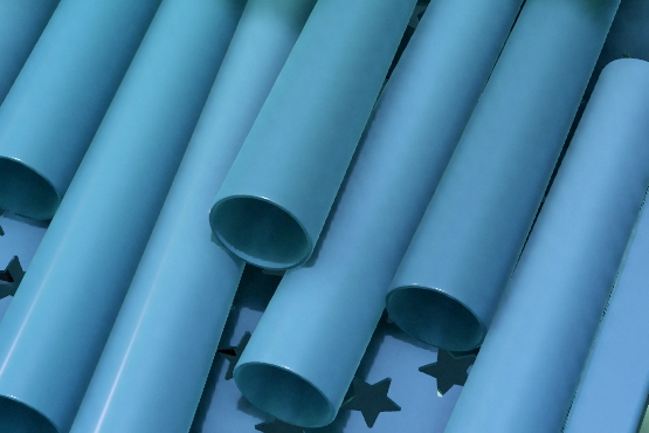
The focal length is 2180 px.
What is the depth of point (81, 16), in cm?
46.5
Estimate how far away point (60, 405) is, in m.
0.42
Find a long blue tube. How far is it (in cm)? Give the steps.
Pixel: (278, 198)
Edges: (273, 86), (365, 125)
Apparent size = √((365 - 273)² + (125 - 86)²) = 100 px
True size ≈ 2.0 cm
Distance = focal length · true size / apparent size = 2180 · 2.0 / 100 = 43.6 cm
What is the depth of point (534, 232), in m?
0.44
